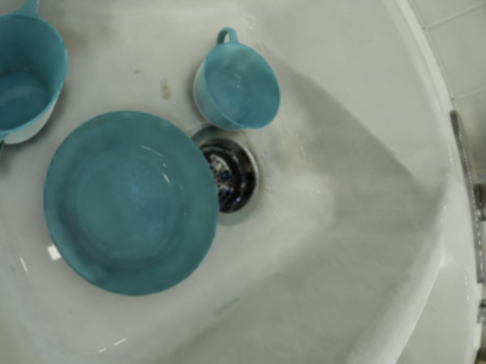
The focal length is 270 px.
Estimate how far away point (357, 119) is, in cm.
32.6
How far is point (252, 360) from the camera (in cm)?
16.4
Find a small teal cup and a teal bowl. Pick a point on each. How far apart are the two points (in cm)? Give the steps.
Small teal cup: at (223, 90), depth ≈ 32.0 cm
Teal bowl: at (132, 215), depth ≈ 22.6 cm
Difference across the image ≈ 15.3 cm
Depth difference = 32.0 - 22.6 = 9.4 cm
Straight-line distance = √(difference across the image² + depth difference²) = √(15.3² + 9.4²) = 18.0 cm
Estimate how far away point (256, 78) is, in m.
0.323
